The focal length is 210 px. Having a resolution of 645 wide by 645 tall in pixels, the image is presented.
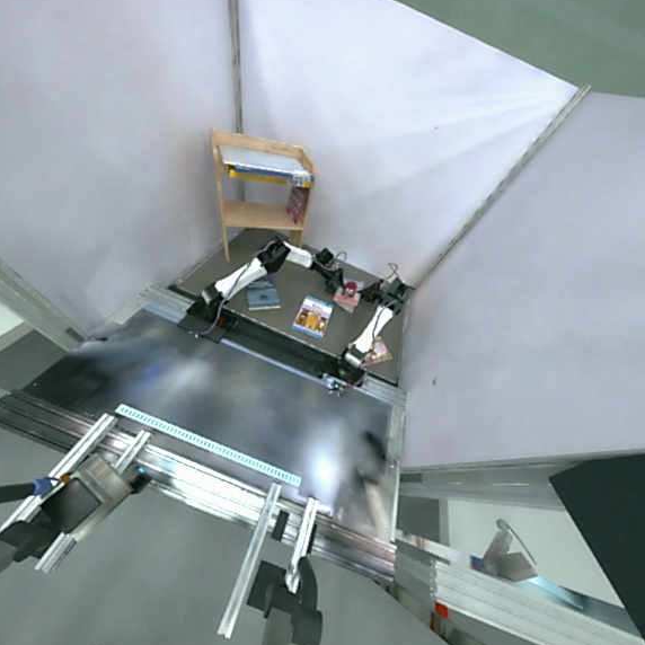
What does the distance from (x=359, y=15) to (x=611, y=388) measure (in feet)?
4.179

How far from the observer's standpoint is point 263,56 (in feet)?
3.039

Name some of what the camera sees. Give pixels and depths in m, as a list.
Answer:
- translucent binder [268,162]: 0.908 m
- blue binder [240,169]: 0.798 m
- wooden shelf [261,219]: 1.093 m

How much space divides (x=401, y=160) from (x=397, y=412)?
1.117m

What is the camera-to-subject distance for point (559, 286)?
20.61 inches

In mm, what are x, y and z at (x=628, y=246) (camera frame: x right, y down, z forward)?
(596, -144, 432)

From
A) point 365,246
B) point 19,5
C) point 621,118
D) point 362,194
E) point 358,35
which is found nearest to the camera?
point 19,5

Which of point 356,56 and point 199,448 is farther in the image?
point 356,56

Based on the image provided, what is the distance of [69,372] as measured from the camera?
67.2cm

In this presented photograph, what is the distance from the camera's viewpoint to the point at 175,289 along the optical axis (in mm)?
984

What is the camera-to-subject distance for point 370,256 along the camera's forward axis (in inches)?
54.45

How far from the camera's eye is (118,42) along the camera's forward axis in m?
0.587

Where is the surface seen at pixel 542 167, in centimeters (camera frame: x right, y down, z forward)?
(76.0, -52.8, 78.3)

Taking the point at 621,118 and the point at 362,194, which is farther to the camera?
the point at 362,194

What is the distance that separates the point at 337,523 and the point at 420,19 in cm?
162.1

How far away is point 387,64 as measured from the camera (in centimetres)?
84.5

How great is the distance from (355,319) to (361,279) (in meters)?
0.349

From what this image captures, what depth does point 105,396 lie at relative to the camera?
2.160 feet
